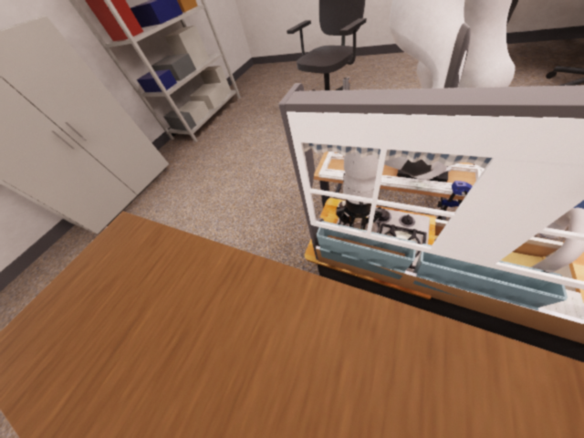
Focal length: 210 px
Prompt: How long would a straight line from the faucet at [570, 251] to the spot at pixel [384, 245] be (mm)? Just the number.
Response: 317

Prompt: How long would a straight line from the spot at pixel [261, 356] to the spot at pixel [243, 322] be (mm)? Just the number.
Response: 72

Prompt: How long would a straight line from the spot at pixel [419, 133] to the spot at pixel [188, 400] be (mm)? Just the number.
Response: 546

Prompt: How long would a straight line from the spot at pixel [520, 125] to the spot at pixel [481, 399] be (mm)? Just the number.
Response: 361

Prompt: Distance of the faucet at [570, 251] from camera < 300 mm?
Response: No.

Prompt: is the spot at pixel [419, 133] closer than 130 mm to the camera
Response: No.

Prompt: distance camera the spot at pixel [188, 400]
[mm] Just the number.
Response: 362

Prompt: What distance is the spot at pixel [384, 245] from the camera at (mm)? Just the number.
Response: 567

